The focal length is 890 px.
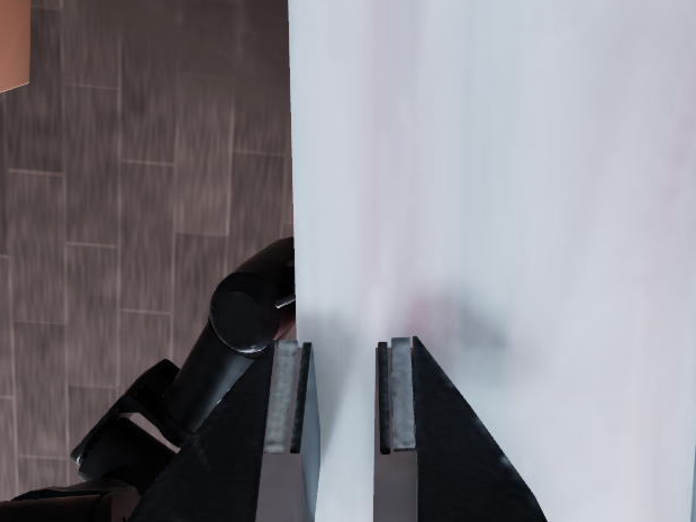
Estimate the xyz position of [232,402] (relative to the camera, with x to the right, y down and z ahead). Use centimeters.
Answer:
(-1.6, 2.0, 12.4)

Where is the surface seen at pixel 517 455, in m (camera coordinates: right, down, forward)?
(0.028, 0.032, 0.146)

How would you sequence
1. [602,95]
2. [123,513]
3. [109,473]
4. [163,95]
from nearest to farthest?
[602,95]
[123,513]
[109,473]
[163,95]

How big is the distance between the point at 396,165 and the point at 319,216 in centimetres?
1.5

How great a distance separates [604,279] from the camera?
0.140m

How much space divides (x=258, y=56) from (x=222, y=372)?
95.4 cm

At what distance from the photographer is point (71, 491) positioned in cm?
69.6

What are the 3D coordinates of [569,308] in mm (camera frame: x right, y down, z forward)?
(35, 8, 141)

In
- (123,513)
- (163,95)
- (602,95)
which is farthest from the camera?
(163,95)

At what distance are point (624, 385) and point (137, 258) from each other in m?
1.692

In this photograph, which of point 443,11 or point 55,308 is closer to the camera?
point 443,11

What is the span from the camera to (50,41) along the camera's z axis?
166.1 centimetres

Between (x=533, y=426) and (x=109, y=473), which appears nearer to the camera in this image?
(x=533, y=426)

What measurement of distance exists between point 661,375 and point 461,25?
65 mm

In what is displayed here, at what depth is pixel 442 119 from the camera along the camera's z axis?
143 millimetres

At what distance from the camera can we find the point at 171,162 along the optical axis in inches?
67.85

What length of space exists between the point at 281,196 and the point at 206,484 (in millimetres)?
1641

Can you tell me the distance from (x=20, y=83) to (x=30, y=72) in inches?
1.93

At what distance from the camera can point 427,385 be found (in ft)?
0.408

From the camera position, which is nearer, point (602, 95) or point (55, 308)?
point (602, 95)

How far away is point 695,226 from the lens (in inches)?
5.58

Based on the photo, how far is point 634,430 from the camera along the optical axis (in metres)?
0.144

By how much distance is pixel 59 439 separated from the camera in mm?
1872
